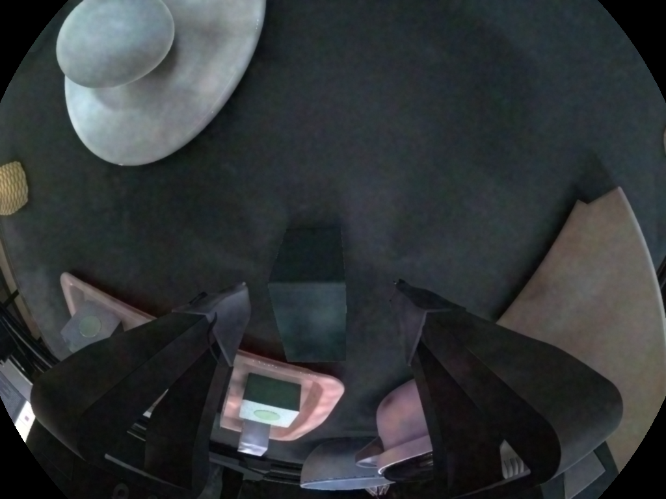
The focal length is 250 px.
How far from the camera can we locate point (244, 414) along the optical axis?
14.1 centimetres

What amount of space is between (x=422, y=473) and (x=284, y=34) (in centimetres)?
22.2

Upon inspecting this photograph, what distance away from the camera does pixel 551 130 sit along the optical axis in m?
0.073

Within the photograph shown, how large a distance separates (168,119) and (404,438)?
0.200 m

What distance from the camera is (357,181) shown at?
88 mm

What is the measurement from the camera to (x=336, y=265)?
2.84 inches

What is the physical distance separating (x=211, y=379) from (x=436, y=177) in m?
0.103

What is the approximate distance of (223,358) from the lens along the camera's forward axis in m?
0.070

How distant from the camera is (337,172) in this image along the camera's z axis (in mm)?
86

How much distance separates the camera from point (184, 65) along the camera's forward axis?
6.1 centimetres

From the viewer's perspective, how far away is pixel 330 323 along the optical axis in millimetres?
72

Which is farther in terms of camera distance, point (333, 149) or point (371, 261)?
point (371, 261)

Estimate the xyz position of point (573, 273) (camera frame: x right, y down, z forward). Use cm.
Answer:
(11.4, 1.1, 7.9)

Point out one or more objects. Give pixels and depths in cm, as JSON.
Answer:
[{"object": "dark green block", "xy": [297, 301], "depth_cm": 6.8}, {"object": "dark pot lid", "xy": [404, 469], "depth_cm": 10.3}, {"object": "white egg", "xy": [151, 45], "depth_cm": 3.9}]

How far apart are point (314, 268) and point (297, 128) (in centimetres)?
4.8

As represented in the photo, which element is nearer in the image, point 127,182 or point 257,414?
point 127,182

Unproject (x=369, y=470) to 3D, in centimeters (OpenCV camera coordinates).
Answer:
(3.5, 21.3, 17.3)

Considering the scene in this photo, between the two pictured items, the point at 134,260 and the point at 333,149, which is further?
the point at 134,260
